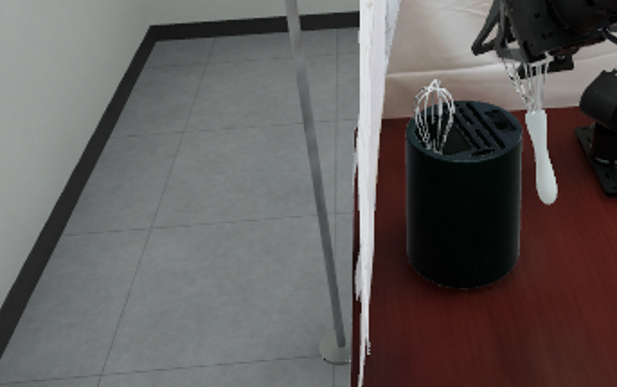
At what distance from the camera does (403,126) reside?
4.298 feet

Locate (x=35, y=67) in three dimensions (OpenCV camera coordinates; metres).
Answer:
(-0.847, -0.395, 2.387)

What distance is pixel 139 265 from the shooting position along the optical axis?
2.25m

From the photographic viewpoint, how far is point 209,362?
1.90m

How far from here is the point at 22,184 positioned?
2.24m

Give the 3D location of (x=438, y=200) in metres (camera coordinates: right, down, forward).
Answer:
(0.163, 0.009, 0.874)

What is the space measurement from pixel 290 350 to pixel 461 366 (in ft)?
3.56

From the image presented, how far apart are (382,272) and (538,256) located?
227 millimetres

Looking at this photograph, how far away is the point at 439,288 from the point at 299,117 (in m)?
1.97

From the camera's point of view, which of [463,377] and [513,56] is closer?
[513,56]

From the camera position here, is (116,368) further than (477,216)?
Yes

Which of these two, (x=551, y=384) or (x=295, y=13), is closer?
(x=551, y=384)

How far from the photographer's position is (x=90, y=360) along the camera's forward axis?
1.96 meters

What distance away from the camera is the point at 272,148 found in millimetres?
2707

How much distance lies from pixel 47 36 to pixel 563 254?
2032mm

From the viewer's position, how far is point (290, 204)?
2.41m

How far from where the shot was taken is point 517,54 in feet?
2.12
